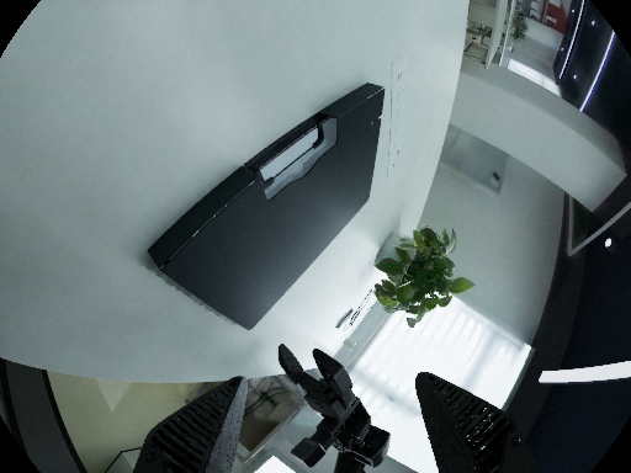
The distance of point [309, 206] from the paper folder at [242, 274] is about 113mm.
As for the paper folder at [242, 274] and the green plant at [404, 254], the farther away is the green plant.
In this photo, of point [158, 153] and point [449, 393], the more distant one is point [158, 153].
